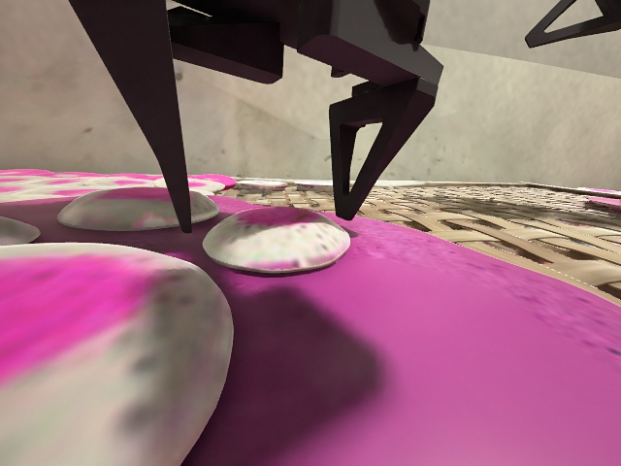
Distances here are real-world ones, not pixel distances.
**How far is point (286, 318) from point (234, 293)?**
around 0.9 inches

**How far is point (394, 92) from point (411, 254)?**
around 3.2 inches

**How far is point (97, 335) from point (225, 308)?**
around 0.9 inches

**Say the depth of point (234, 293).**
around 3.0 inches

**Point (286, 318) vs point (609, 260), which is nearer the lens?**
point (286, 318)

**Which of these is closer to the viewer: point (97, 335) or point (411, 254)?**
point (97, 335)

